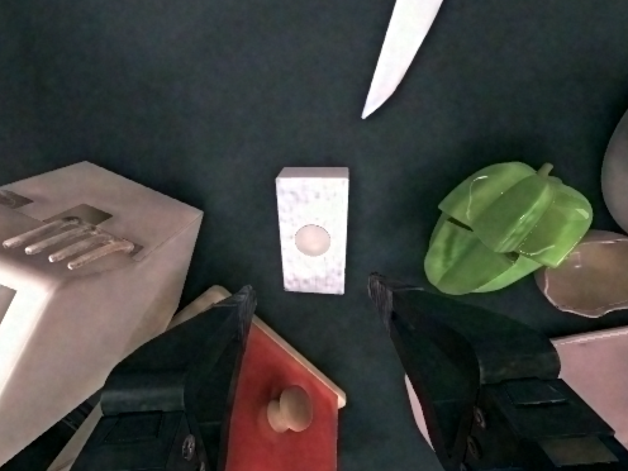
Measure the white block at 324,227 to the spot at pixel 222,252, straight line. I need it in centimetres. No need to be exact.
Straight line: 8 cm.
The toy fork at 110,238 is how far from the camera, in centimetres? No need to be exact.
Its depth is about 10 cm.
How much distance lies between the toy fork at 110,238 and the green toy at 546,219, point to point, in centimetres? No need to be exact.
About 16 cm.
What is the direct line distance between the spot at pixel 602,147 and the spot at pixel 488,22, in centimetres? No need to be exact.
roughly 8 cm
At what distance from the camera does the white block at 324,227 appear, in centimetres? No need to be exact.
I'd say 15 cm.
Tell me the distance from the camera to the spot at pixel 323,127. I need it in centimetres. No need to be exact.
Somewhere near 14 cm.
How do the spot at pixel 222,252 and the green toy at 546,219 compare, which is closer to the camera?
Looks like the green toy at 546,219.
How far is the spot at pixel 50,412 from where the picture was taken, in centimetres? No need to be exact.
10 cm.
